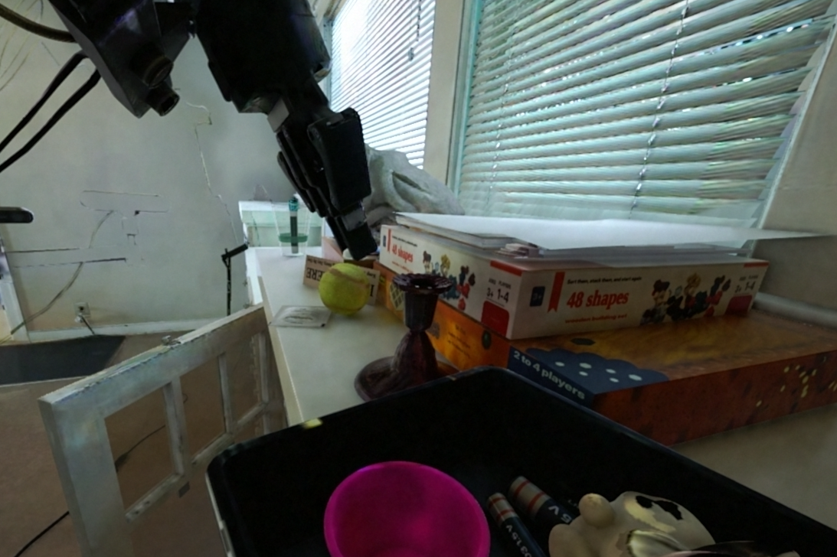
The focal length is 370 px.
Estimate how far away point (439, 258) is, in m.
0.348
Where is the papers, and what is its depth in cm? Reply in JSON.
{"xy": [586, 235], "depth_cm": 31.2}
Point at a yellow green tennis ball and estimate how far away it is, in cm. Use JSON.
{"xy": [338, 295], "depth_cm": 42.7}
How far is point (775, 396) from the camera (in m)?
0.257
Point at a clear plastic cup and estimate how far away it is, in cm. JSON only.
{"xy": [289, 226], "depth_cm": 78.1}
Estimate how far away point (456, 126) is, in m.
0.850
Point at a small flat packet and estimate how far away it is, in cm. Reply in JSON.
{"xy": [322, 314], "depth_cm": 45.3}
